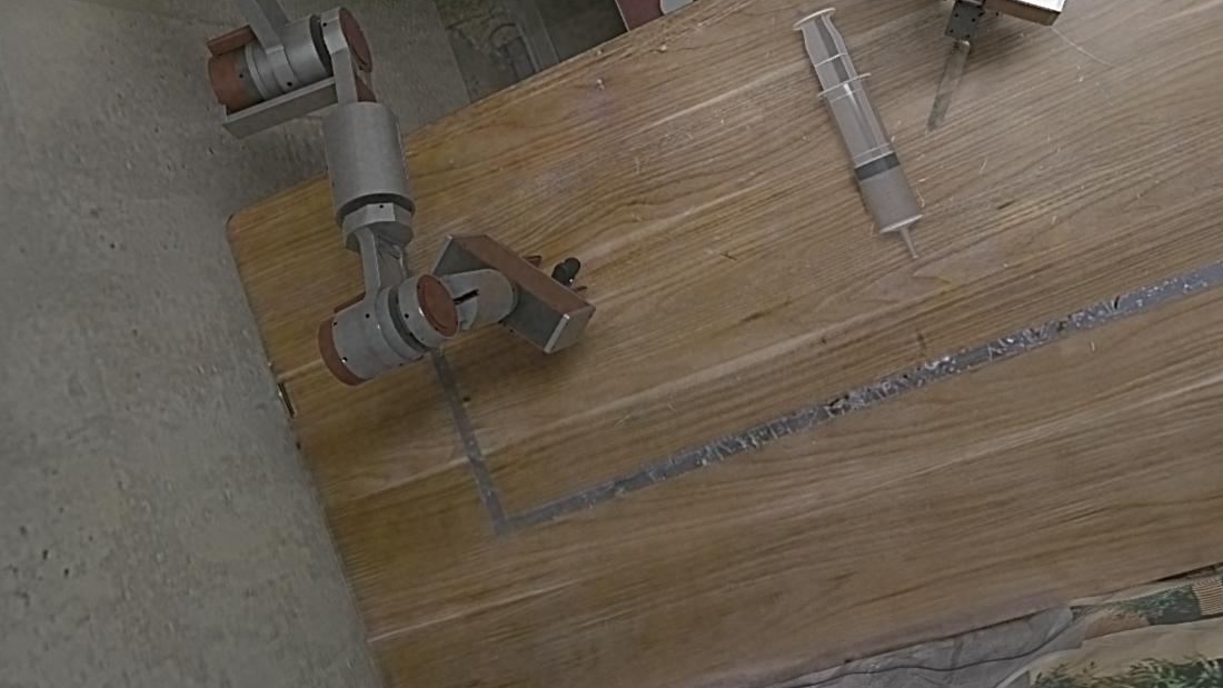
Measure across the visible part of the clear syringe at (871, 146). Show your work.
Physical span ≈ 24.4 cm
Opposite edges: (808, 16), (910, 225)
Span in pixels = √((910 - 808)² + (225 - 16)²) = 233 px
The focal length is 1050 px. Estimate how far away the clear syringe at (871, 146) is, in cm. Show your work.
Depth = focal length · physical span / span in pixels = 1050 · 24.4 / 233 = 110.0 cm
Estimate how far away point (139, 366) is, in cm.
114.3
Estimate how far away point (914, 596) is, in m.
1.124
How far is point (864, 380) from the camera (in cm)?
113.2
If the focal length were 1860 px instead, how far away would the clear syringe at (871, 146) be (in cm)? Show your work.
Depth = focal length · physical span / span in pixels = 1860 · 24.4 / 233 = 194.8 cm
